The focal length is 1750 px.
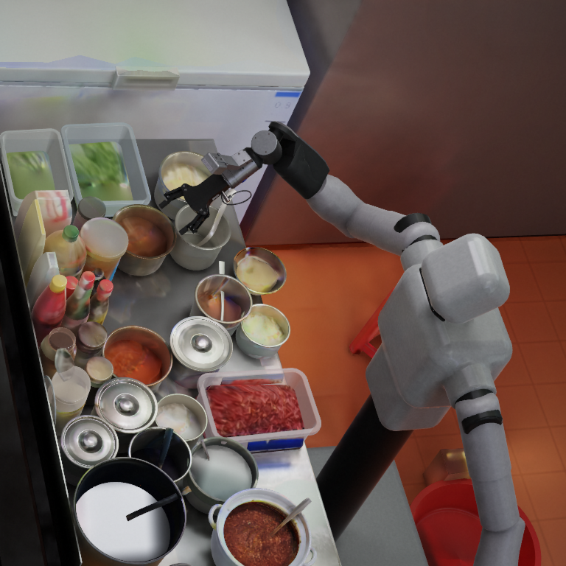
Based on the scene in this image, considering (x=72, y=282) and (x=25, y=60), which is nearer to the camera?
(x=72, y=282)

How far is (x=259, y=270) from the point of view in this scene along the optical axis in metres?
4.136

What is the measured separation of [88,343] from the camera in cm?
376.3

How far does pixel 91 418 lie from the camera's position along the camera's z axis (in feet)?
12.014

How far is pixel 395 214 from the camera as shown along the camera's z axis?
12.771 feet

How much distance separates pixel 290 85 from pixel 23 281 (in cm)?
109.1

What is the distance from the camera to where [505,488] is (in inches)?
142.90

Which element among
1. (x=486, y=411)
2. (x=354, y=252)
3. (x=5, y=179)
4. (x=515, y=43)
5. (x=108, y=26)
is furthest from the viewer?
(x=354, y=252)

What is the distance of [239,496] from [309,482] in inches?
10.09

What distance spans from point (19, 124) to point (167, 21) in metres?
0.466

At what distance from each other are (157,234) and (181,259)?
8.1 cm

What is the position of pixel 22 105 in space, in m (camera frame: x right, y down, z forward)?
(-0.652, -0.445, 4.373)

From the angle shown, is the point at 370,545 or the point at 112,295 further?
the point at 370,545

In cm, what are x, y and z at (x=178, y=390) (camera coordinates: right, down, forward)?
(-23.2, 24.1, 389.2)

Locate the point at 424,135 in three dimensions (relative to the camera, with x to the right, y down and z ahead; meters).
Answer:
(0.401, -0.418, 4.966)

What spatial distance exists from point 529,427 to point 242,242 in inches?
54.69

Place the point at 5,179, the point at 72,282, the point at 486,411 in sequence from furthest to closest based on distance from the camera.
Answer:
the point at 5,179, the point at 72,282, the point at 486,411

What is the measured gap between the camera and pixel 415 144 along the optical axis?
196.38 inches

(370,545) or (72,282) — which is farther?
(370,545)

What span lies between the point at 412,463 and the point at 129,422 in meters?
1.479

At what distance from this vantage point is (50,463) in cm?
363.9

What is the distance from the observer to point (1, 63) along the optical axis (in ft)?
13.924

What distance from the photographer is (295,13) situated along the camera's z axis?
4753mm
